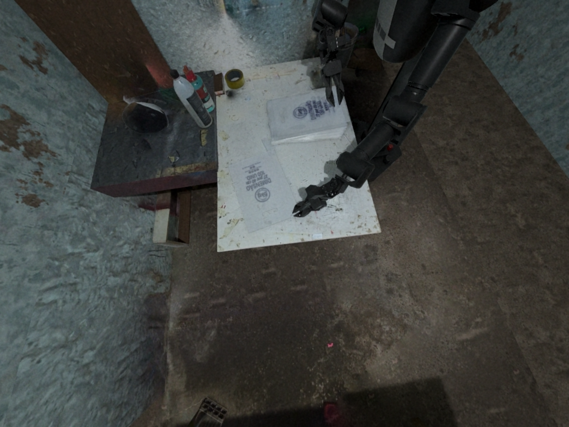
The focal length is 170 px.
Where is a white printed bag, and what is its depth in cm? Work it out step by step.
Pixel: (298, 112)
Edge pixels: (271, 120), (341, 106)
Size in the image = sqrt((341 - 271)^2 + (120 - 106)^2) = 71 px
Real size ≈ 40.7 cm
Distance from the camera = focal length * real size / size in the image = 170 * 40.7 / 71 = 97.5 cm
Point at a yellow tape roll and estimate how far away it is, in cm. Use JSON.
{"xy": [231, 74], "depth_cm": 113.7}
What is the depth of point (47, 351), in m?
0.75
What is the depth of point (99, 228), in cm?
101.9
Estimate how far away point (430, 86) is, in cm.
58.1
